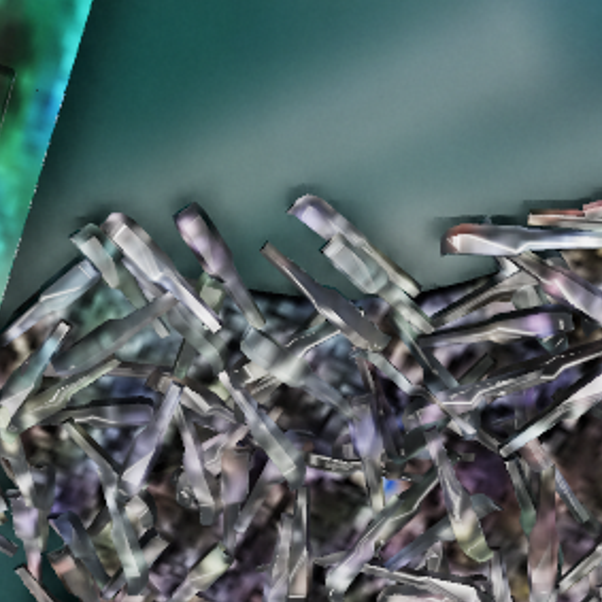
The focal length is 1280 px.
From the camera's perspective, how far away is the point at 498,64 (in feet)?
0.341

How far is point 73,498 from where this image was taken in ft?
0.435

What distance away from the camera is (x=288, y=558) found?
12.8 cm

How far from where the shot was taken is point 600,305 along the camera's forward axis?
112 mm

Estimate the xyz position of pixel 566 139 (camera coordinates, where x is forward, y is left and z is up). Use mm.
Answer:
(108, -22, 13)

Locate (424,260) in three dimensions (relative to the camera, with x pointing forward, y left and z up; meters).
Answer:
(0.115, -0.011, 0.004)

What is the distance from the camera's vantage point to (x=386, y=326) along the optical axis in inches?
4.65

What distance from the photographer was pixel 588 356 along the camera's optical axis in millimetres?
116

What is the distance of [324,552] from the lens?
0.130 metres

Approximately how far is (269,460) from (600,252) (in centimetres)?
3.7

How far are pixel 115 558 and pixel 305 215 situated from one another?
0.049 meters

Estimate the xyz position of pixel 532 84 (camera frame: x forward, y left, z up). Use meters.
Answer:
(0.105, -0.019, 0.018)

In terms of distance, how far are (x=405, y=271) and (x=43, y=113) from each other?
0.035 m

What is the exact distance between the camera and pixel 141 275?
0.115 m

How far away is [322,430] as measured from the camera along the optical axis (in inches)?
4.90
